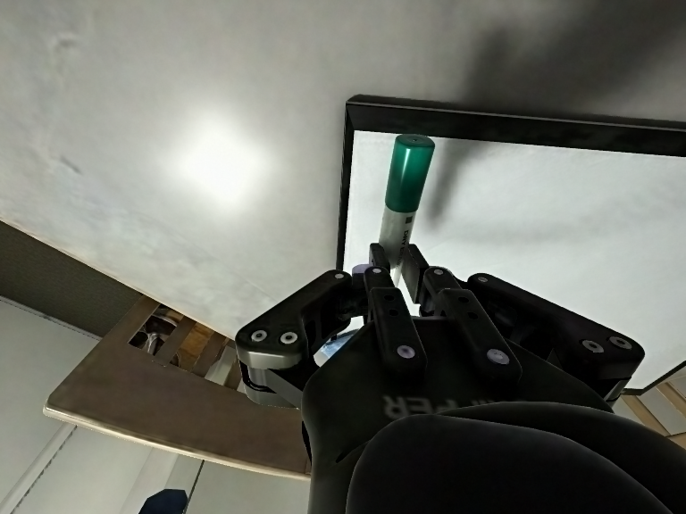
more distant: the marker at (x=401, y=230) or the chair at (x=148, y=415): The chair
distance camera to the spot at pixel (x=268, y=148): 0.257 m
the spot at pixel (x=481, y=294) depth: 0.117 m
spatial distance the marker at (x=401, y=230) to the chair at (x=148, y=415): 0.475 m
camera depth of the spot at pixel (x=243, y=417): 0.468 m
